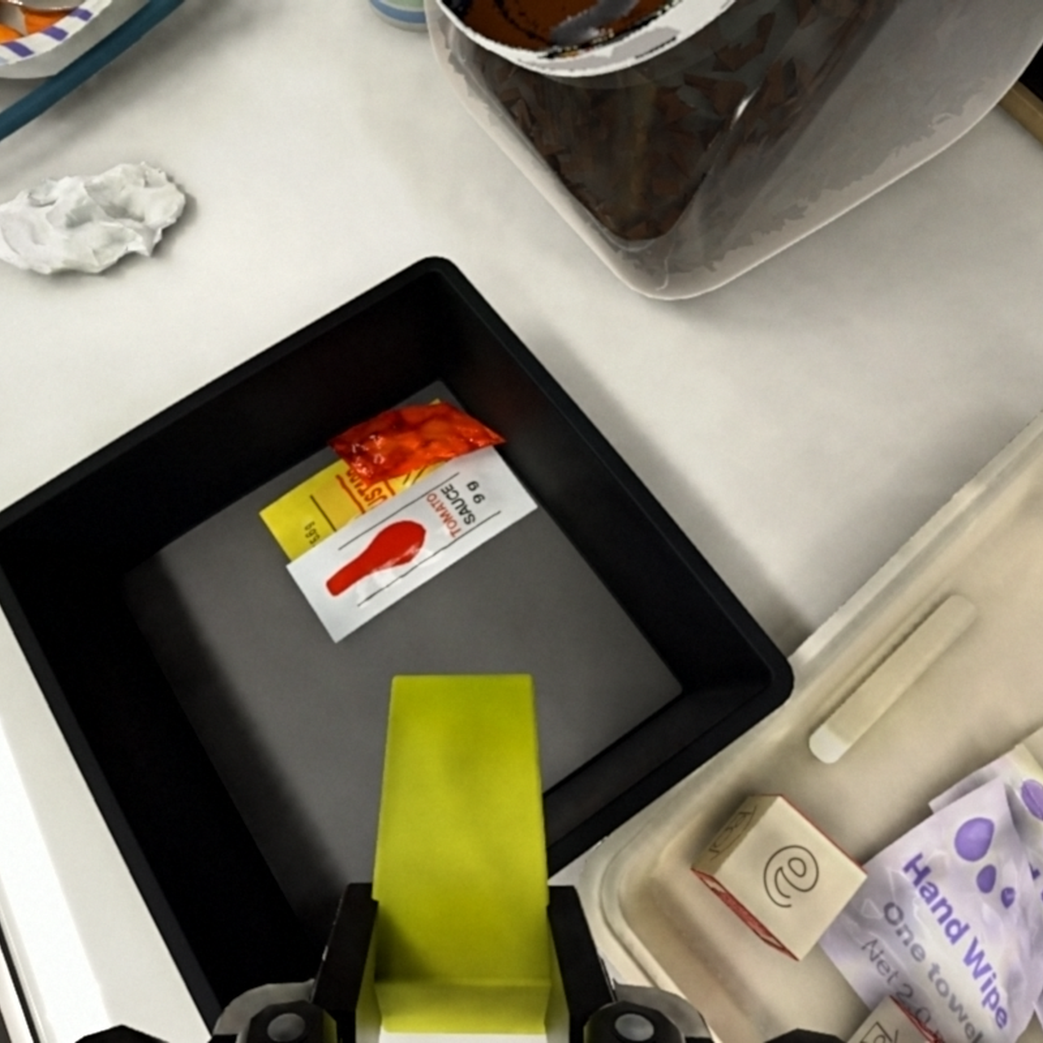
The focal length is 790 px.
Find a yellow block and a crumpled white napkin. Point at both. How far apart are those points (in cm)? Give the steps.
Yellow block: pixel (449, 750), depth ≈ 15.3 cm
Crumpled white napkin: pixel (132, 202), depth ≈ 32.7 cm
Gap in the image plane ≈ 22.1 cm
Depth gap = 32.7 − 15.3 = 17.4 cm
Straight-line distance = √(gap in the image plane² + depth gap²) = √(22.1² + 17.4²) = 28.1 cm
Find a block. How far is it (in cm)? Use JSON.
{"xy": [781, 878], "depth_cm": 21.2}
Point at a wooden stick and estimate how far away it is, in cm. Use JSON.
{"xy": [906, 656], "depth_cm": 25.5}
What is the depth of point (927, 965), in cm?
22.2
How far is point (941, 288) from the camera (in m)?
0.303
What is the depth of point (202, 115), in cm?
35.2
